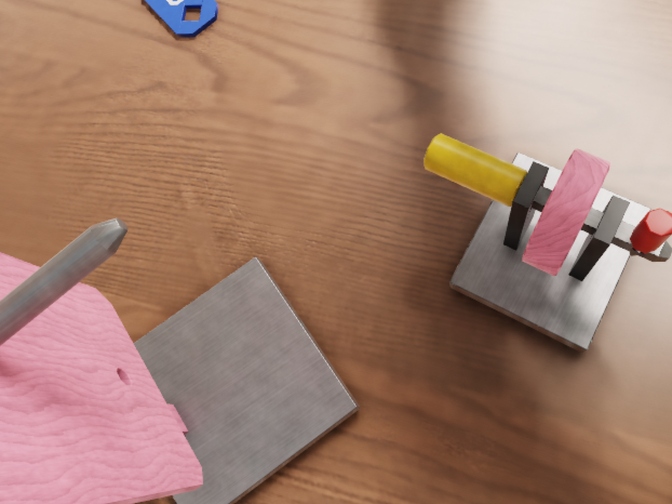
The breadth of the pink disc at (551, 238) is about 2.2 cm.
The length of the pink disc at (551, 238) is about 7.1 cm.
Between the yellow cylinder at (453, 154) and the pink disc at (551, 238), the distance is 7.7 cm.
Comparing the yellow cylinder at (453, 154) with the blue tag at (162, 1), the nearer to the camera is the yellow cylinder.
